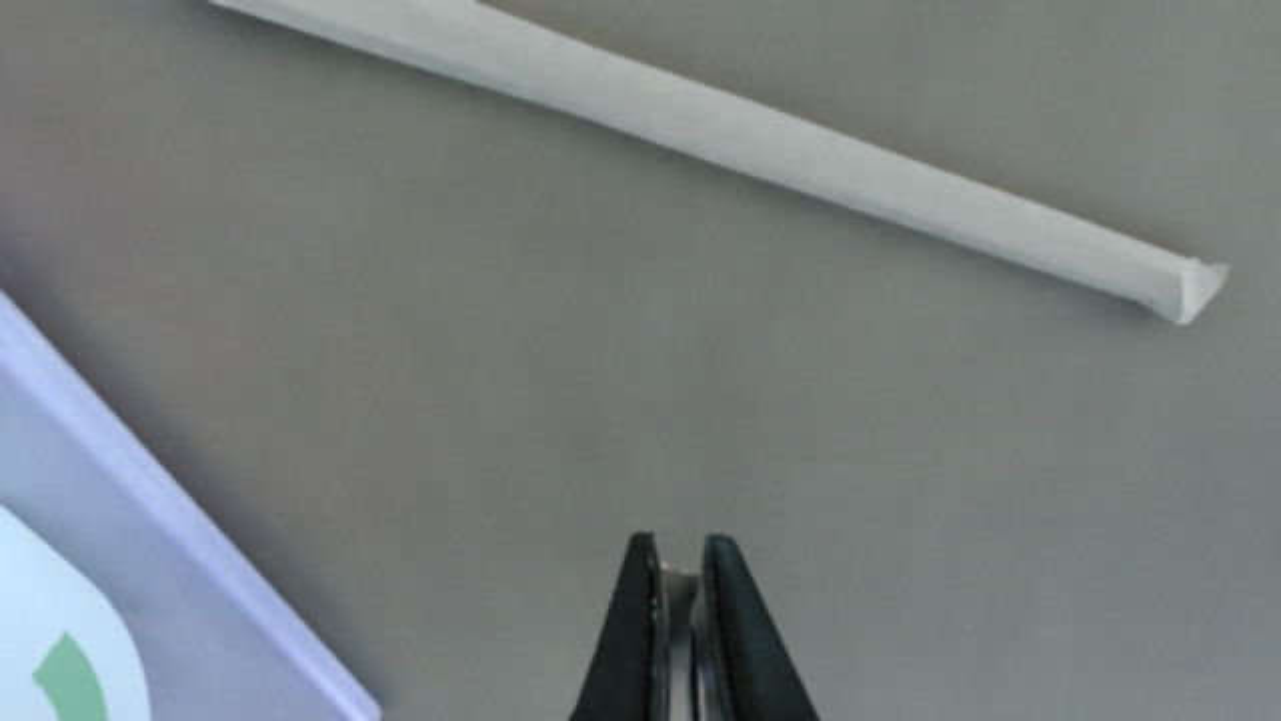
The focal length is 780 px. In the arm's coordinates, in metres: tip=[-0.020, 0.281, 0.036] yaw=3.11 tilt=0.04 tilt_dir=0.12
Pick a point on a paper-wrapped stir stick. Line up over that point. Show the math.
Paper-wrapped stir stick: pixel (843, 175)
Where the gripper would land: (676, 413)
Error right in the picture ≈ 0.021 m
Error up in the picture ≈ 0.048 m
Picture right, in the arm's axes = (cos(yaw), sin(yaw)) = (cos(3.11), sin(3.11)) = (-1.000, 0.032)
Picture up, in the arm's axes = (-sin(yaw), cos(yaw)) = (-0.032, -1.000)
Move = error right × picture right + error up × picture up = 0.021 × (-1.000, 0.032) + 0.048 × (-0.032, -1.000) = (-0.023, -0.047) m
Target = tip + move = (-0.020, 0.281) + (-0.023, -0.047) = (-0.043, 0.234) m
Length of the move = √((-0.023)² + (-0.047)²) = 0.052 m
Already lined up (within 0.02 m)? 0.052 ≥ 0.02, so no
